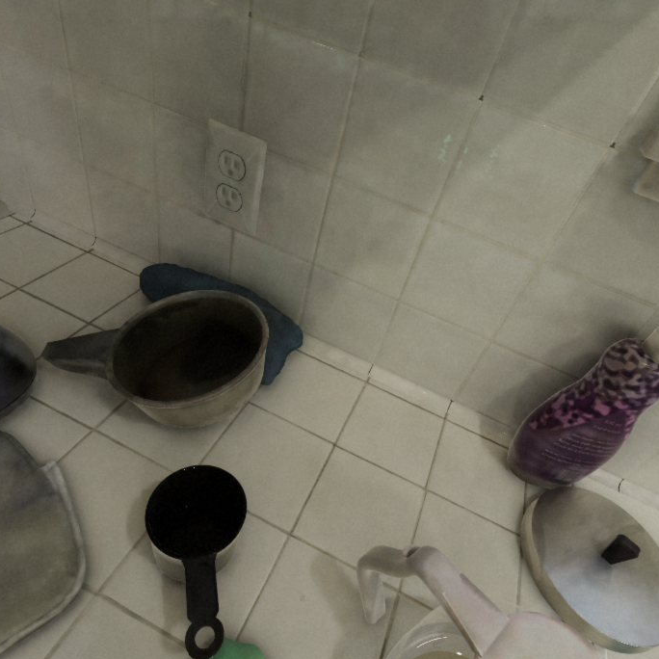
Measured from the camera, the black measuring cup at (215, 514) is 41.1 centimetres away.
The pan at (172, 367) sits 51.8 centimetres from the camera.
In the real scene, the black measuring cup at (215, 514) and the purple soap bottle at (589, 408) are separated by 37.5 centimetres, point to point.
